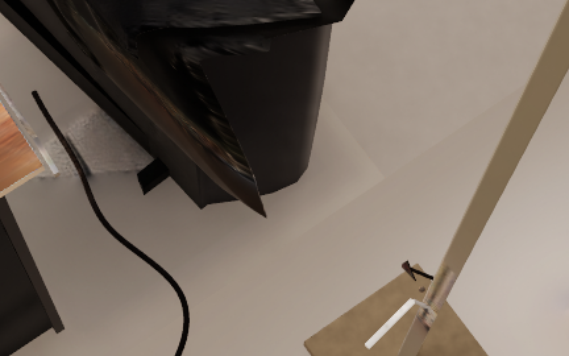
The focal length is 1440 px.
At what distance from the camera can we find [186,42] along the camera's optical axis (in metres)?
1.394

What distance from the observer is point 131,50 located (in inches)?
54.72

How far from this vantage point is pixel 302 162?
1850 millimetres

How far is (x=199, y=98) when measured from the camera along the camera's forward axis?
1443mm

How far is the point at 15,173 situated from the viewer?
4.346 feet

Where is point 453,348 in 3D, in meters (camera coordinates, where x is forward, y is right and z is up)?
(1.815, 0.212, -0.213)

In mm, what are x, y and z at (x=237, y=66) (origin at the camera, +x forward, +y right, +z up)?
(1482, -48, 115)

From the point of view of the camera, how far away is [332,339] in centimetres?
181.4

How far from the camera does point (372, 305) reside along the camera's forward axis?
183.0 cm

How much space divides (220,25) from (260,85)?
0.571 feet

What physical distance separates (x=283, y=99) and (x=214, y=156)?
12.1 cm

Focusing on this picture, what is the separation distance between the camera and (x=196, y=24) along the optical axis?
137.2cm

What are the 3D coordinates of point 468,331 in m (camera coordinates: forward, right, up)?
(1.822, 0.231, -0.193)

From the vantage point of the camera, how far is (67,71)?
191.8 centimetres
